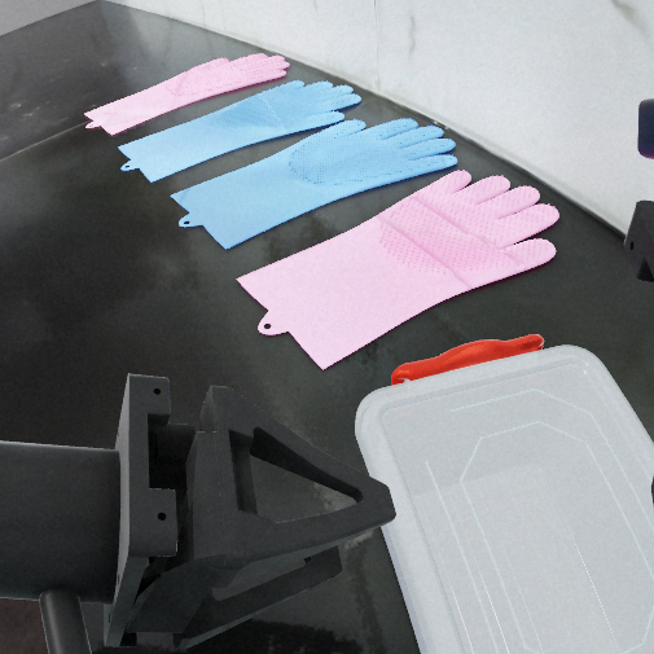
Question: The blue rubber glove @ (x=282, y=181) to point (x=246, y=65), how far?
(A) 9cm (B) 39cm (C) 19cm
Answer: B

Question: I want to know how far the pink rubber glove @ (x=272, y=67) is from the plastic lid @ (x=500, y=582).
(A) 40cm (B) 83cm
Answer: B

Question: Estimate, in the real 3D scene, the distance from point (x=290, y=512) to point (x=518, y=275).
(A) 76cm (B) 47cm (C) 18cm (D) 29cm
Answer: D

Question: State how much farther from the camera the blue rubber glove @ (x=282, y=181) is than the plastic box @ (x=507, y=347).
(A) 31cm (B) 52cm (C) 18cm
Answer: A

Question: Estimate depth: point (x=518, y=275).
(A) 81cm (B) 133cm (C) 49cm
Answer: C

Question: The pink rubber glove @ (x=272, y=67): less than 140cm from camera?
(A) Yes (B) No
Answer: A

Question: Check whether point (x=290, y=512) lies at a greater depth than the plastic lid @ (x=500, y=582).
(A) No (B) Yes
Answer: B

